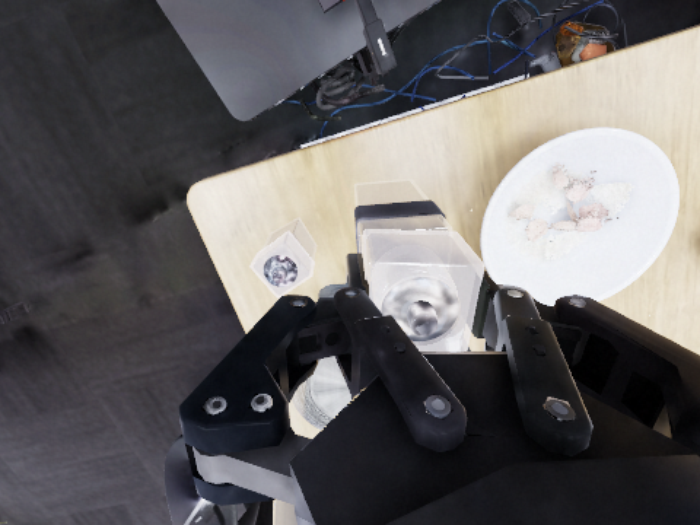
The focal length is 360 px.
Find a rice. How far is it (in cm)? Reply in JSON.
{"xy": [550, 247], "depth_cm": 35.2}
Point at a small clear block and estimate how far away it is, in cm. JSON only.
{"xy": [292, 244], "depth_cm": 29.6}
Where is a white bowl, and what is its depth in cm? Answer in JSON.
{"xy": [568, 276], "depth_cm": 34.9}
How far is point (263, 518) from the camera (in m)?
0.831
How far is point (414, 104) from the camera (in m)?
1.035
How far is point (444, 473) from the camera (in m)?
0.069
